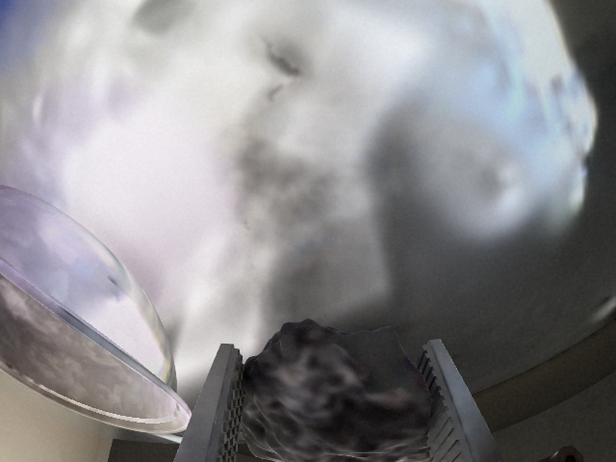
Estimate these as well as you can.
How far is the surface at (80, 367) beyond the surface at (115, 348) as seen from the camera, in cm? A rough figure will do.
About 9cm.
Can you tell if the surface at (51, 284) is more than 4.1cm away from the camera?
Yes.
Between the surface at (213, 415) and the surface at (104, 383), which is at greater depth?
The surface at (104, 383), it's more distant.
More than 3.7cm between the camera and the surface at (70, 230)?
Yes.
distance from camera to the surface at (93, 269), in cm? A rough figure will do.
That's 8cm.
